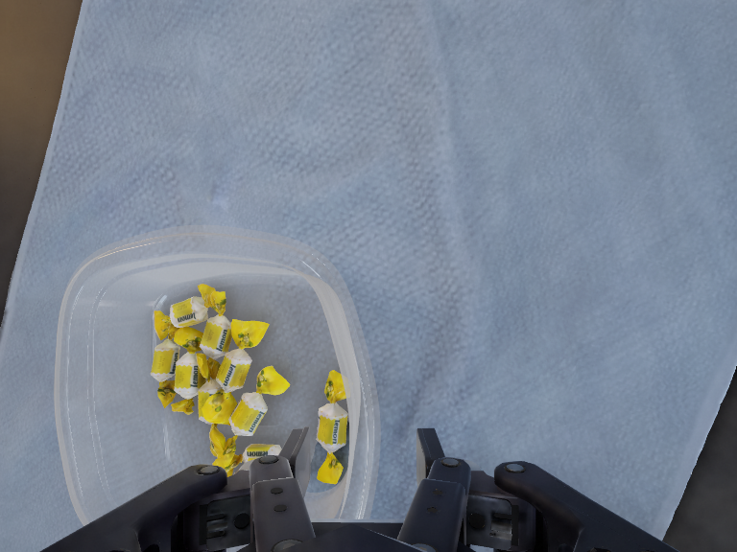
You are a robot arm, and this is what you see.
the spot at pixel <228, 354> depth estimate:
28 cm.
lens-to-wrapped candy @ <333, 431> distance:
26 cm.
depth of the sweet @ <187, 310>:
28 cm.
